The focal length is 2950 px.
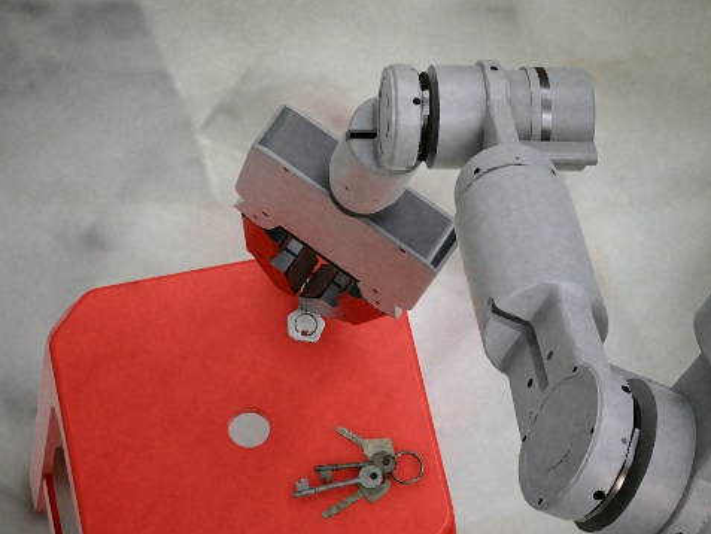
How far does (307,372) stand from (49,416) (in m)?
0.244

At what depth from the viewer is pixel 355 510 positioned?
2223mm

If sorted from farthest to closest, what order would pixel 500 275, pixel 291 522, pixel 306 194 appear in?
pixel 291 522, pixel 306 194, pixel 500 275

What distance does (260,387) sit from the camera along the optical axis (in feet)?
7.419

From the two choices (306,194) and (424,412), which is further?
(424,412)

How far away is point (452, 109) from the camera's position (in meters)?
1.813

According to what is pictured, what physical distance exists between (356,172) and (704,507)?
416 millimetres

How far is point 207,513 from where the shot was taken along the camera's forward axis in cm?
222.0

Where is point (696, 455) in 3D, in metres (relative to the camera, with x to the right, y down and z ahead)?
(0.182, 0.100, 1.569)

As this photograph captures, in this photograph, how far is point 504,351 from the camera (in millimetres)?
1672

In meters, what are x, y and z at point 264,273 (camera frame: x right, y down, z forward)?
(-0.071, 0.005, 2.299)

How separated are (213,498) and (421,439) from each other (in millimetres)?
164

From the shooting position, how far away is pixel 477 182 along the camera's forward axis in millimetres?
1742

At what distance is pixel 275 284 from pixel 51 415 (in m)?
0.242

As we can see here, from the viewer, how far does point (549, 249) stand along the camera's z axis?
1.673 meters

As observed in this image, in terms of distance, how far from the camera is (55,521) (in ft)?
8.322

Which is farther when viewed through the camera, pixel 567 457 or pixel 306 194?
pixel 306 194
